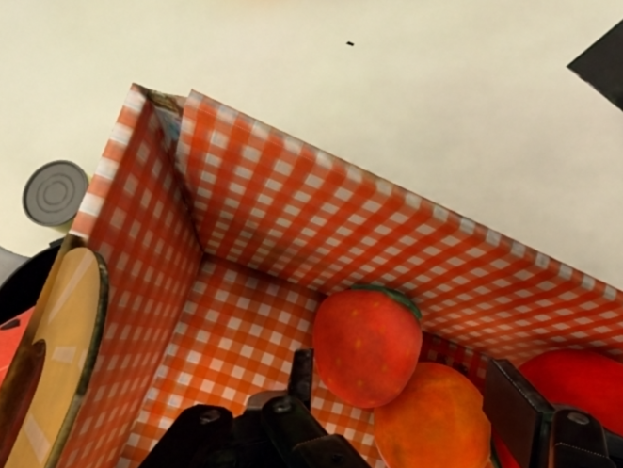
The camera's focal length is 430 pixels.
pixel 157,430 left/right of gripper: left
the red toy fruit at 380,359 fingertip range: 0.3 in
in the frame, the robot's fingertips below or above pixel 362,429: above
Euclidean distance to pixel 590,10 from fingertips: 12.7 in
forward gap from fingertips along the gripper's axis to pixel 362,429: 1.6 in
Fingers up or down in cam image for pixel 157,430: down
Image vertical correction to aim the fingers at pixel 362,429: down
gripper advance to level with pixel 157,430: 0.7 in
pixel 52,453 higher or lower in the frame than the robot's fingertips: lower
